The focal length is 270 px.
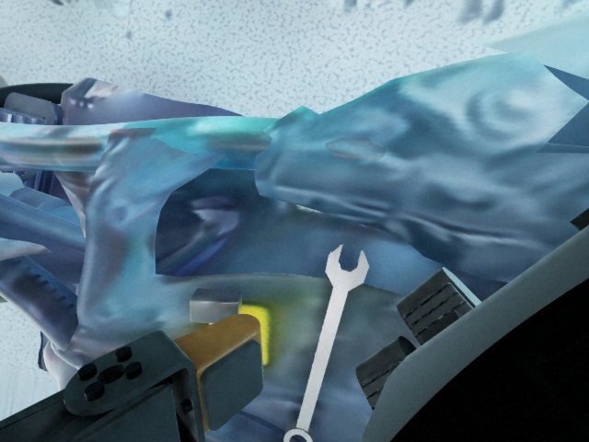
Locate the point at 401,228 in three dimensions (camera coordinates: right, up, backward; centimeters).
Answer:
(5.2, -0.4, -13.0)

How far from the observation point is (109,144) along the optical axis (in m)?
0.13

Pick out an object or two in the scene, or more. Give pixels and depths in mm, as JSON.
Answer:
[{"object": "silver flat wrench", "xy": [346, 282], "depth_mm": 124}]

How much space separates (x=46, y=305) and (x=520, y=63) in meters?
0.26

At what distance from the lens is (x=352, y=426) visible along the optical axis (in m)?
0.14

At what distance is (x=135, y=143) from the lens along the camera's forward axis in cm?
13.0

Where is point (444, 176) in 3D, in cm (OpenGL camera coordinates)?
(6.2, 1.8, -11.0)

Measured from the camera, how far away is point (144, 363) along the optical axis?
73 mm

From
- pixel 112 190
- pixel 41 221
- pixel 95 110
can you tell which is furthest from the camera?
pixel 95 110

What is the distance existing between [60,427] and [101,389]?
0.034 feet

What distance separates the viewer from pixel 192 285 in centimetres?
13.1

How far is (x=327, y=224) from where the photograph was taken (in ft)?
0.47

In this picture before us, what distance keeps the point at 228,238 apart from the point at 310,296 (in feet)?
0.20

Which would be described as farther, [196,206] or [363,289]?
[196,206]

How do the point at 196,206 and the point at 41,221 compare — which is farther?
the point at 41,221

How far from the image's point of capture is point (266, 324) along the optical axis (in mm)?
141

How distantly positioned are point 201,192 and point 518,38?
0.16 m

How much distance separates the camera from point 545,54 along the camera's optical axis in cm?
10.3
